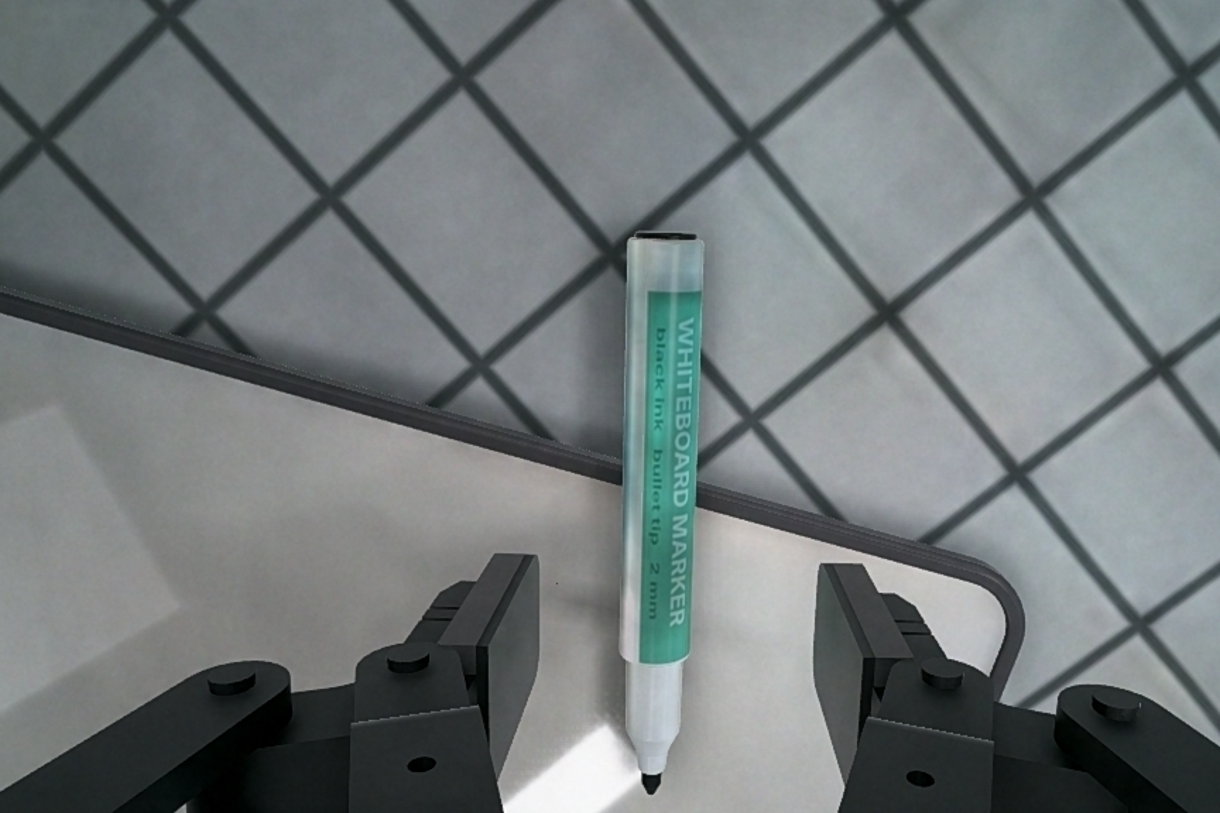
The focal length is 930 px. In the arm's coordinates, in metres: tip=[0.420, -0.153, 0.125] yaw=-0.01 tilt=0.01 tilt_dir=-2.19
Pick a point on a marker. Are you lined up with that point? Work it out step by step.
Marker: pixel (667, 645)
Spot straight below the gripper: (681, 543)
Gap right in the picture ≈ -0.002 m
Gap up in the picture ≈ -0.022 m
Picture right, in the arm's axes = (cos(yaw), sin(yaw)) = (cos(-0.01), sin(-0.01)) = (1.000, -0.010)
Picture up, in the arm's axes = (-sin(yaw), cos(yaw)) = (0.010, 1.000)
Move = gap right × picture right + gap up × picture up = -0.002 × (1.000, -0.010) + (-0.022) × (0.010, 1.000) = (-0.002, -0.022) m
Target = tip + move = (0.420, -0.153) + (-0.002, -0.022) = (0.418, -0.175) m
Distance to move = √((-0.002)² + (-0.022)²) = 0.022 m
Lined up (within 0.02 m)? 0.022 ≥ 0.02, so no
